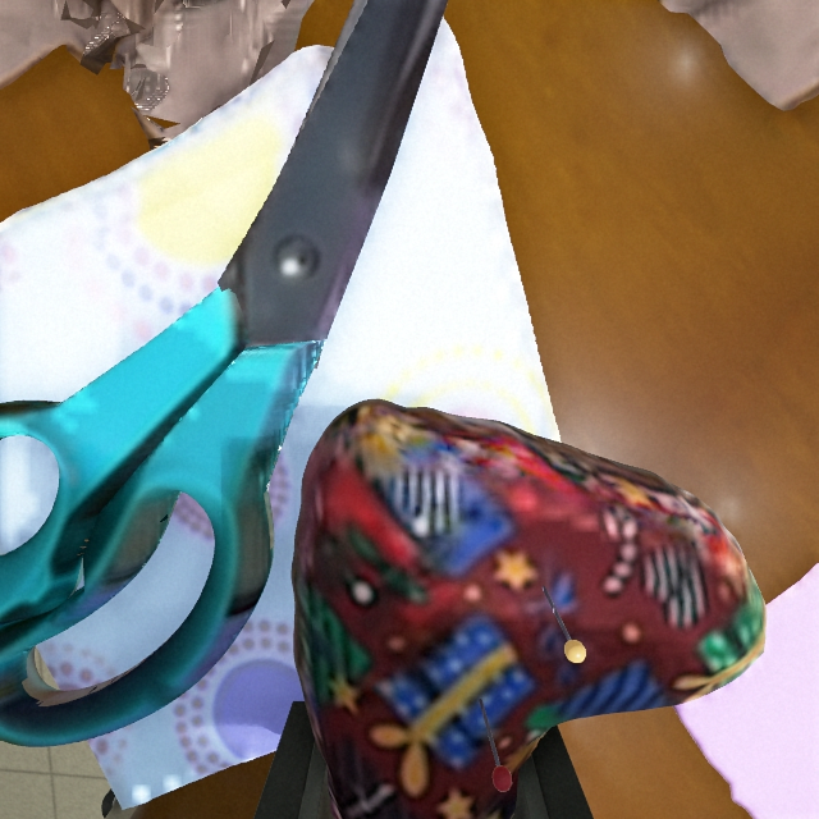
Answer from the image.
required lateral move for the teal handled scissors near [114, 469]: left
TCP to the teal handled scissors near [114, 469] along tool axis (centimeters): 1.0
